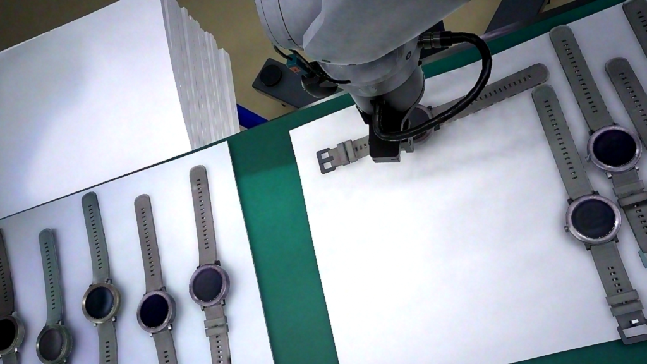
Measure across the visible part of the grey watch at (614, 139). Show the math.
Physical span ≈ 4.6 cm
Edge pixels: (586, 155), (631, 130)
Span in the image = √((631 − 586)² + (155 − 130)²) = 51 px
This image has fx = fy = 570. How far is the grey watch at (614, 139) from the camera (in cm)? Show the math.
Depth = focal length × physical span ÷ span in the image = 570 × 4.6 ÷ 51 = 51.4 cm
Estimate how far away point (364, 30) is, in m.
0.32
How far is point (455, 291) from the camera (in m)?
0.56
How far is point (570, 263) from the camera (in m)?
0.53
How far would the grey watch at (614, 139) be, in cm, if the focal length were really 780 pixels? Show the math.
Depth = focal length × physical span ÷ span in the image = 780 × 4.6 ÷ 51 = 70.4 cm
